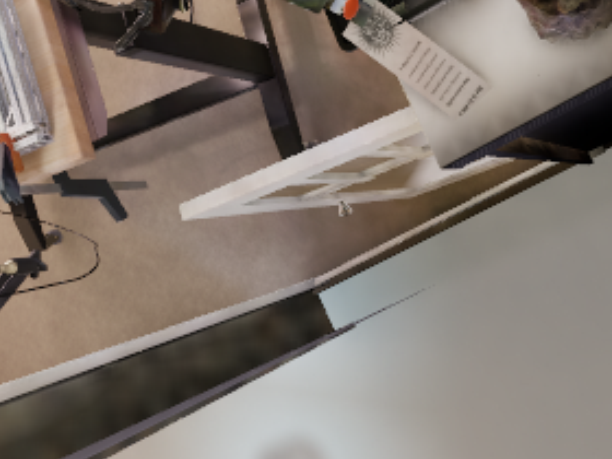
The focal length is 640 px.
**what depth is the point at [514, 147] at**
About 84.8 cm.

**Measure the straight-line distance from the point at [431, 49] to the bookmark at [438, 84].**
About 3.7 cm.

**How far is the bookmark at [438, 84] from me, looking through this camera?**
About 67.0 cm.

**How far is the point at [508, 171] away from the point at [12, 407]?**
About 125.0 cm.

